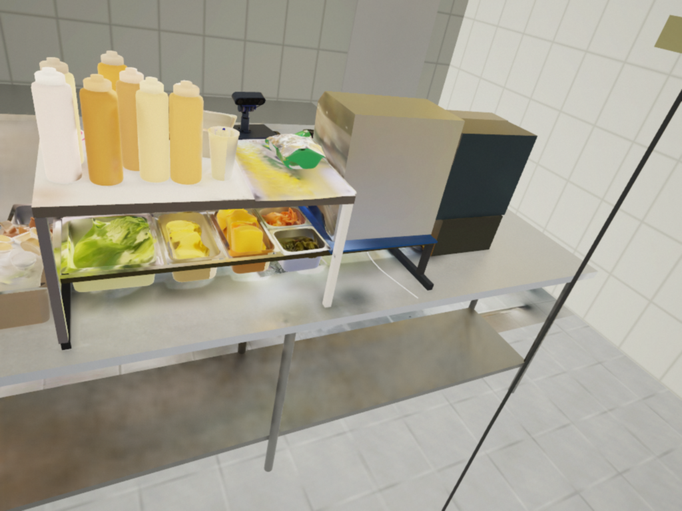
depth to the dark orange sauce bottle @ column 100, row 170: 1.20 metres
the dark orange sauce bottle @ column 100, row 170 ↔ the large box @ column 399, row 166 distance: 0.94 metres
the rack @ column 160, row 195 to point column 139, row 238 dist: 0.26 metres
camera-to-point column 272, row 400 distance: 2.17 metres
camera-to-rack @ column 160, row 195 distance: 1.24 metres
the large box @ column 399, row 166 z distance from camera: 1.63 metres
point column 240, row 105 depth estimate: 2.17 metres
